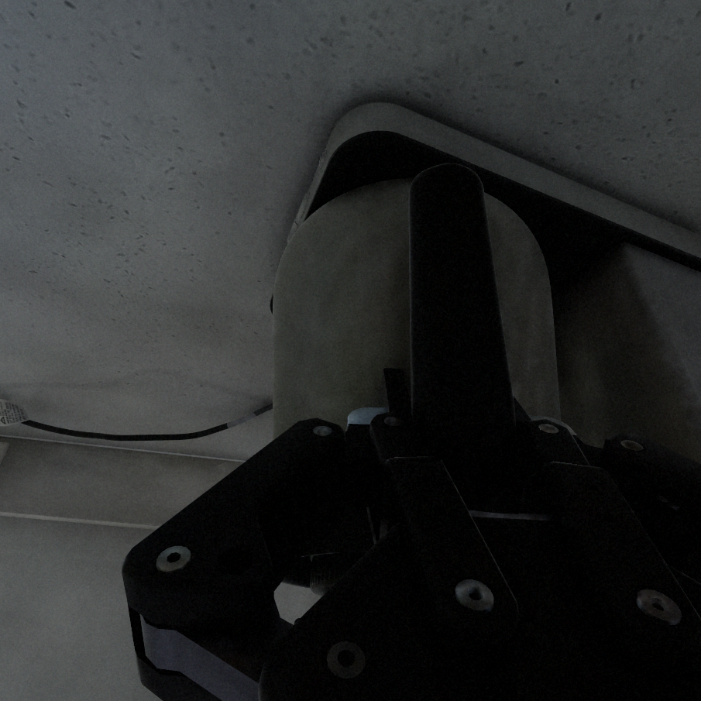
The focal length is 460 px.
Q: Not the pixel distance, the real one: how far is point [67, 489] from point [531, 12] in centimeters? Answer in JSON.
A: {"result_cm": 71.1}
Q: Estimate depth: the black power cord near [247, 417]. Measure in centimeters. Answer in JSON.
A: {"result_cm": 53.3}
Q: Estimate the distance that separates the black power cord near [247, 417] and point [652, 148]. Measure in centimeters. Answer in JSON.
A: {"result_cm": 43.9}
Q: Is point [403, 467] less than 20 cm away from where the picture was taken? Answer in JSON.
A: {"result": true}
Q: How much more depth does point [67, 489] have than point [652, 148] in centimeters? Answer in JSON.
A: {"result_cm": 36.4}
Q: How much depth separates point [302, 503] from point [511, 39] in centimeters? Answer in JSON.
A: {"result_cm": 9.8}
